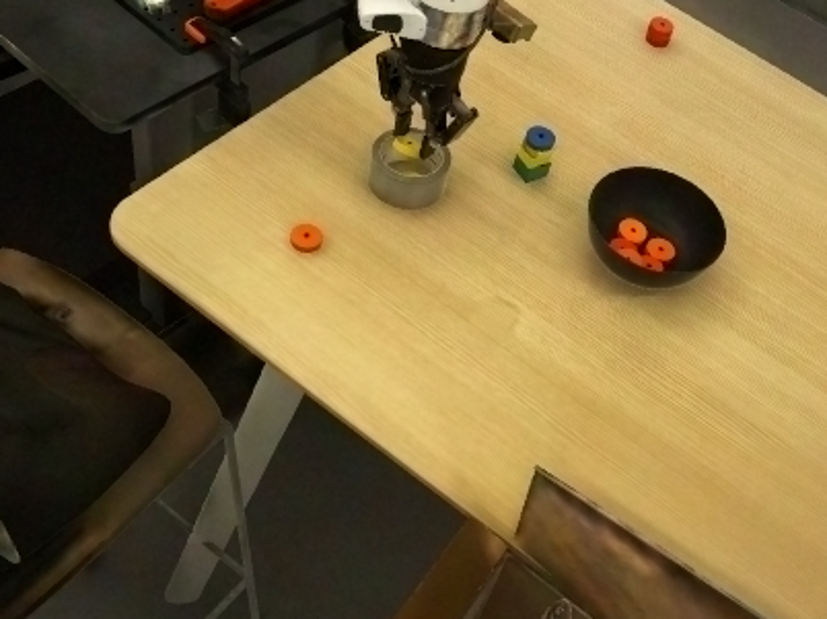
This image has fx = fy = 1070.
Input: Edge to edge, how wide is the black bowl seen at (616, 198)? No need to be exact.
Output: Best guess: 0.2 m.
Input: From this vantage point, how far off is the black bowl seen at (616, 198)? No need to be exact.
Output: It's about 1.3 m away.
